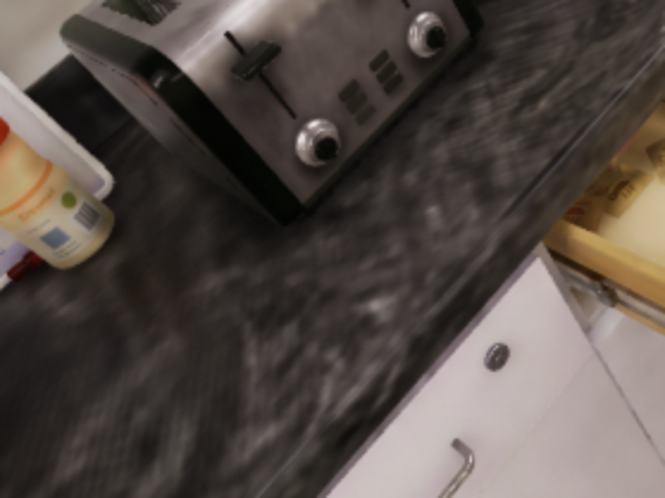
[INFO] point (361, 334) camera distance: 22.4in
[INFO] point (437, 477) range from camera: 24.8in
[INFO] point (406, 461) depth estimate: 23.7in
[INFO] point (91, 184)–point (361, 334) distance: 18.0in
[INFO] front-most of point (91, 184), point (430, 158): Point (430, 158)
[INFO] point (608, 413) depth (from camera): 29.4in
